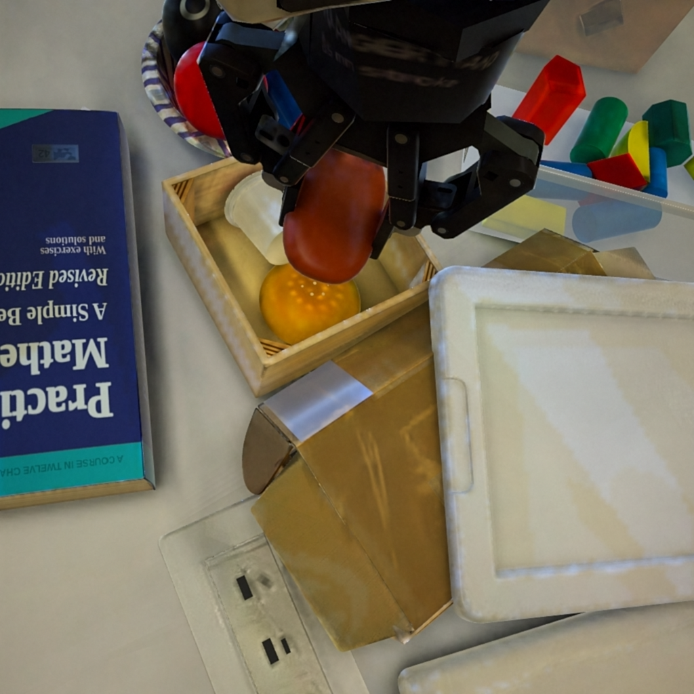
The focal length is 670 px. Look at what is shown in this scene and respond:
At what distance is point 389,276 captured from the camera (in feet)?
1.568

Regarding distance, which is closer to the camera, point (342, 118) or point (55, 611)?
point (342, 118)

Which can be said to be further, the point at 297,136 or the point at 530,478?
the point at 530,478

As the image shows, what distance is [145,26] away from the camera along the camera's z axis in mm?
515

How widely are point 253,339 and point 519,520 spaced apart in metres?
0.186

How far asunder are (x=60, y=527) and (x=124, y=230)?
0.177 m

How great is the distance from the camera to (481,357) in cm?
40.2

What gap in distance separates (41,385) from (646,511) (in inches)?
14.34

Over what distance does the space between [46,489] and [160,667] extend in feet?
0.385

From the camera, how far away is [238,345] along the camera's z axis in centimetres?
40.8

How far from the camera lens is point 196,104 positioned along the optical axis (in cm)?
42.6

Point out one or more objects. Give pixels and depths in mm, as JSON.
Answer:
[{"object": "brown cardboard packaging", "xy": [341, 509], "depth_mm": 359}, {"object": "red block", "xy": [564, 85], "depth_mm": 499}, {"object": "dark green block", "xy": [669, 117], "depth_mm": 550}, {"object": "green cylinder", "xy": [596, 149], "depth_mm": 528}]

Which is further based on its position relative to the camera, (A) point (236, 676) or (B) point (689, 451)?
(B) point (689, 451)

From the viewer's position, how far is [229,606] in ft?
1.254

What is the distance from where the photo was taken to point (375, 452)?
37.2 centimetres

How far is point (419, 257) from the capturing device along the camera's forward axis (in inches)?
16.95

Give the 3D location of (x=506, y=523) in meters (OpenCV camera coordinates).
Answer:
(0.092, 0.102, 0.384)

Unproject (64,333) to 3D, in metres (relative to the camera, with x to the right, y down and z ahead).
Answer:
(-0.157, -0.008, 0.372)
